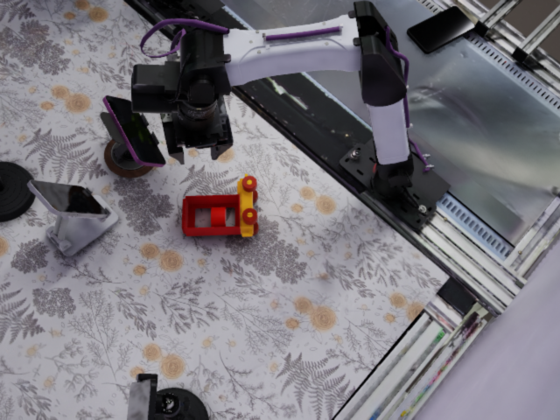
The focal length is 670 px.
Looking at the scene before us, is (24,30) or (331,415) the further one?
(24,30)

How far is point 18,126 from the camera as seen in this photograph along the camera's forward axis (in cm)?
124.9

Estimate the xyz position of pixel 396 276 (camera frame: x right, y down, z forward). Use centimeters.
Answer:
(21.2, 12.1, 121.7)

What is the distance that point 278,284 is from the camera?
46.43 inches

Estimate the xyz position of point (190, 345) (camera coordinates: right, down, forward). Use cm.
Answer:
(-14.7, 22.2, 111.1)

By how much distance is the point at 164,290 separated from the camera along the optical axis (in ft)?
3.762

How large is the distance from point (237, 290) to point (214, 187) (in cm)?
20.3

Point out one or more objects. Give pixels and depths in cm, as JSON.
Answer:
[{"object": "white phone stand", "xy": [62, 235], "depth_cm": 112.5}]

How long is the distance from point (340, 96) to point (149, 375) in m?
0.742

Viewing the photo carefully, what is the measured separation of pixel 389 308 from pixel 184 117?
49.1 centimetres

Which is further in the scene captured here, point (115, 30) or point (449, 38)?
point (449, 38)

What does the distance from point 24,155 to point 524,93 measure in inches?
40.52

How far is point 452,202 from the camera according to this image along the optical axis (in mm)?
1313

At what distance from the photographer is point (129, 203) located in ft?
3.969

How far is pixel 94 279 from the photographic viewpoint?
1139 millimetres

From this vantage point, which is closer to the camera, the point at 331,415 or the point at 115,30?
the point at 331,415

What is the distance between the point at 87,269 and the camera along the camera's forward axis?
114.6cm

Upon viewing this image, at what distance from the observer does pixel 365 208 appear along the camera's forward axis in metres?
1.271
